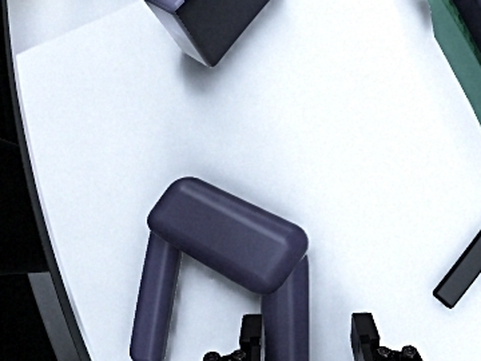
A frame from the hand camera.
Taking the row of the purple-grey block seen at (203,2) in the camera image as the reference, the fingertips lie below it.
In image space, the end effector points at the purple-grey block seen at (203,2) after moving up.
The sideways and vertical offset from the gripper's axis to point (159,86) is 8.4 cm to the left and 9.0 cm up.
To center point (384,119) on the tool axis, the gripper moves 4.7 cm to the right and 7.2 cm up.
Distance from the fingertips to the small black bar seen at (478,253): 10.3 cm.
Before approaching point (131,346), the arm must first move 9.3 cm to the left and 3.5 cm down.
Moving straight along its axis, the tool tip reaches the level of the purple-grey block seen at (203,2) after 6.8 cm.
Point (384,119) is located 12.2 cm from the end effector's fingertips.
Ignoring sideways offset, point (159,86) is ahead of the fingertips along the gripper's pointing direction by 11.1 cm.
